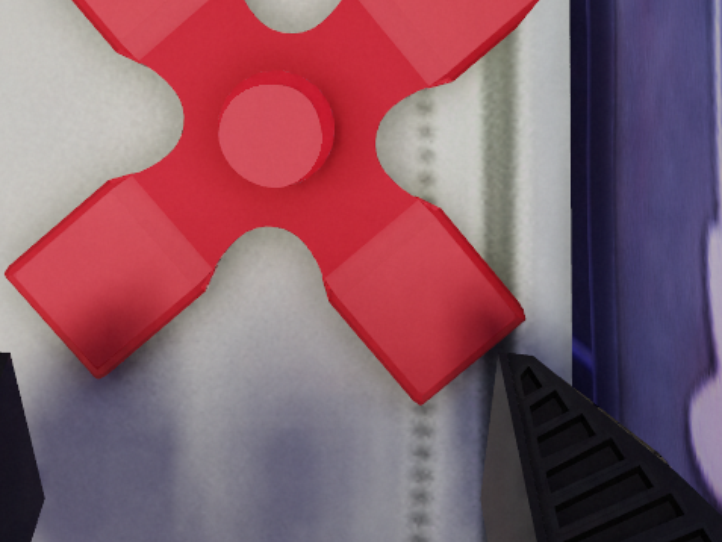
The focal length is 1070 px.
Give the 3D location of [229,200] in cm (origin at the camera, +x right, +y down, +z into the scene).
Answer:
(-2.7, -1.5, 22.2)

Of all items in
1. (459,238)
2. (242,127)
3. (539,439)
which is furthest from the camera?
(459,238)

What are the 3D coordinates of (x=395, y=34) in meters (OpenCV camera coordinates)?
(0.007, -0.049, 0.219)

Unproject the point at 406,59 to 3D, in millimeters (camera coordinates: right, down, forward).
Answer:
(9, -43, 220)

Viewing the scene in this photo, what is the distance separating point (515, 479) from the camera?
0.403ft

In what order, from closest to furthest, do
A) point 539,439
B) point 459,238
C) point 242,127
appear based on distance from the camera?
point 539,439 < point 242,127 < point 459,238

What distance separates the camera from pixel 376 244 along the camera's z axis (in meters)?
0.22

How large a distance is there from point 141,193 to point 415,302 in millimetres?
62

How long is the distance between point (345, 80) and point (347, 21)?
0.01m

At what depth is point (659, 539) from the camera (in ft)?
0.36

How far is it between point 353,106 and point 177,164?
0.126 ft

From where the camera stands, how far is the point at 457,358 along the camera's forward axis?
0.23 meters

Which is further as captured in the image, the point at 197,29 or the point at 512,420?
the point at 197,29

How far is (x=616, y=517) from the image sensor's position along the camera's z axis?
0.372ft

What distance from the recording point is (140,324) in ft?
0.73

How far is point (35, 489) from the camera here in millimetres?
144

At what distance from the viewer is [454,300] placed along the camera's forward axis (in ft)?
0.74

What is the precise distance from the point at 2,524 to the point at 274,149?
9.6 centimetres

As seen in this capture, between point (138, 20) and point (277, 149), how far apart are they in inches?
1.66

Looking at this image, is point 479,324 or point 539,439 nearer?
point 539,439

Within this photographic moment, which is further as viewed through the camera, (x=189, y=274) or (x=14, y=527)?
(x=189, y=274)

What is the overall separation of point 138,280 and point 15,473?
0.296 feet

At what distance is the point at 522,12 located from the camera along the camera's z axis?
0.22m
